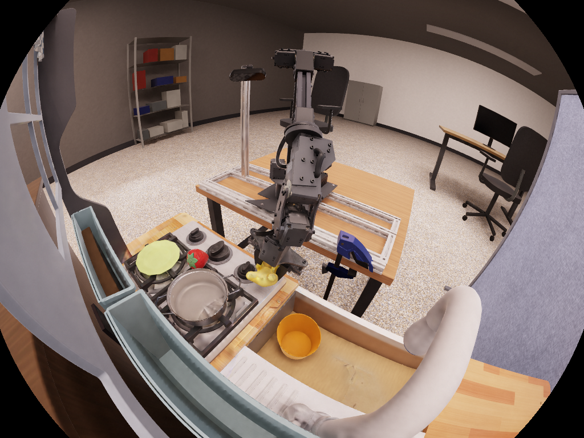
further back: the orange bowl near (299, 335) or the silver metal pot near (201, 308): the orange bowl
further back: the stove knob near (222, 254) or the brown rectangular slab near (98, 263): the stove knob
further back: the faucet near (437, 336) or the spot at pixel (242, 228): the spot at pixel (242, 228)
